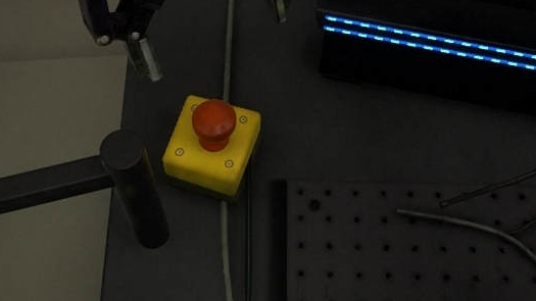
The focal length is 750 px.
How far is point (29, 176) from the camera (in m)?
0.548
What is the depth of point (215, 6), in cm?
82.4
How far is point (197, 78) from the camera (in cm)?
78.0
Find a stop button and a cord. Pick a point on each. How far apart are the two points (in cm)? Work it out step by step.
Stop button: pixel (218, 145), depth ≈ 67.1 cm
Cord: pixel (530, 222), depth ≈ 67.4 cm
Difference in the image plane ≈ 28.7 cm
Depth difference = 67.4 − 67.1 = 0.3 cm
Total distance = √(difference in the image plane² + depth difference²) = √(28.7² + 0.3²) = 28.7 cm
